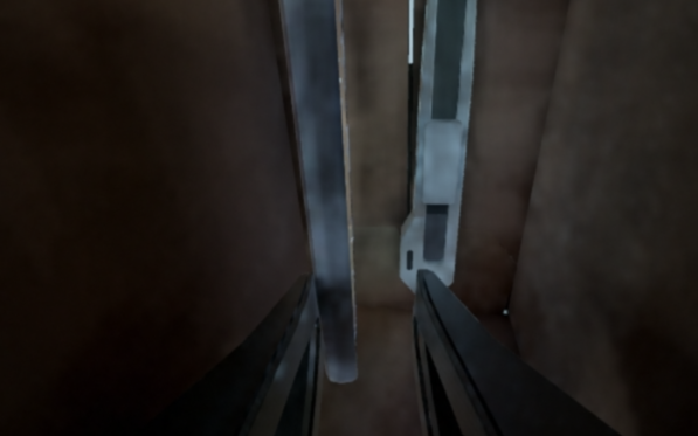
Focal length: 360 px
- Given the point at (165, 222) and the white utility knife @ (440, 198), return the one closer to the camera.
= point at (165, 222)
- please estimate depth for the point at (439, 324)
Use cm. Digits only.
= 7.0
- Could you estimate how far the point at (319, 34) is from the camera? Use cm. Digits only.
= 6.6
